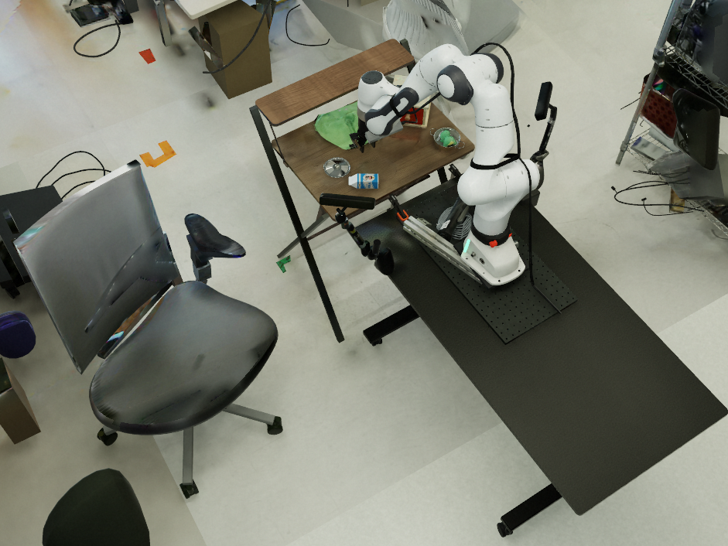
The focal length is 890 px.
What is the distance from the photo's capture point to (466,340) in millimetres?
2835

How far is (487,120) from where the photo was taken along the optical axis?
2554 millimetres

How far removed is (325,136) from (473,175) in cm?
86.3

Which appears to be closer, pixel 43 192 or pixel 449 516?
pixel 449 516

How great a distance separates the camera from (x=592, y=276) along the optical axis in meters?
2.986

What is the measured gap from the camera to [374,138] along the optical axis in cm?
299.5

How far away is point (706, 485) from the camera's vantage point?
335.8 cm

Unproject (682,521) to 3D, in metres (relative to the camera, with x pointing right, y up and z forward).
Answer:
(1.169, -0.912, 3.278)

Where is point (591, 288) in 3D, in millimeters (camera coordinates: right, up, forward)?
(755, -50, 2959)

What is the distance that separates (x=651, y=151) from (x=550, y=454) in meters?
1.942

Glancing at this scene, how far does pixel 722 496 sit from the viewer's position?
3.335 m

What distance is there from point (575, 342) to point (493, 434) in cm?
74.9

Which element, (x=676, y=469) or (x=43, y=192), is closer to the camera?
(x=676, y=469)

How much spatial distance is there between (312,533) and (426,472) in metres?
0.483

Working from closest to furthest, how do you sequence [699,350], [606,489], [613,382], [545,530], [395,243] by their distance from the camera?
[606,489] < [613,382] < [395,243] < [545,530] < [699,350]

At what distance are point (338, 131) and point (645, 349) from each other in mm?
1349

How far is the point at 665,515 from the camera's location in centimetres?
328.9

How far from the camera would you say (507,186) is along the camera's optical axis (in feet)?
8.688

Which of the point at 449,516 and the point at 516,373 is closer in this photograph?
the point at 516,373

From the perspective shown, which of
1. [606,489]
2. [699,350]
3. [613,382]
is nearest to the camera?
[606,489]

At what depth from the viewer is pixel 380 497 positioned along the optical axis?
129.76 inches

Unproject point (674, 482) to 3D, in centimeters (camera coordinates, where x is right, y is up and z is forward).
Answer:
(116.7, -78.7, 336.1)

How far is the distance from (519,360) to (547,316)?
188 millimetres
